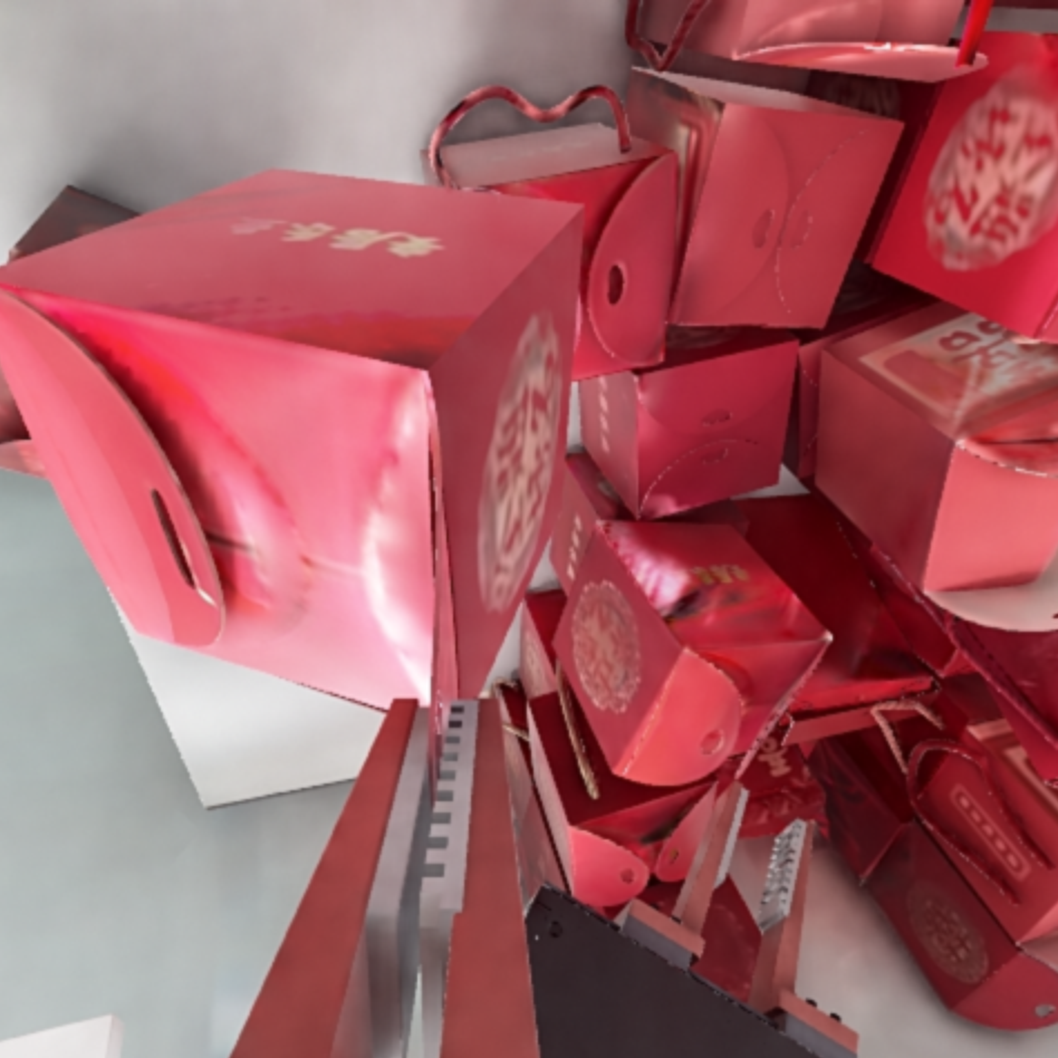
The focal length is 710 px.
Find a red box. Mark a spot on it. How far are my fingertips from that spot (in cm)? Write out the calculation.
Where the fingertips would meet: at (447, 758), depth ≈ 10.7 cm
Red box: at (635, 215), depth ≈ 27.8 cm
Ahead = object depth − fingertip depth = 27.8 − 10.7 = 17.1 cm
Right of the fingertips ≈ 5.9 cm
Down from the fingertips ≈ -15.8 cm
Total distance = √(ahead² + right² + down²) = √(17.1² + 5.9² + (-15.8)²) = 24.0 cm
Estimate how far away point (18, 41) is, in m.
0.28
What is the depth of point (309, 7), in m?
0.29
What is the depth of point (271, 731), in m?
0.55
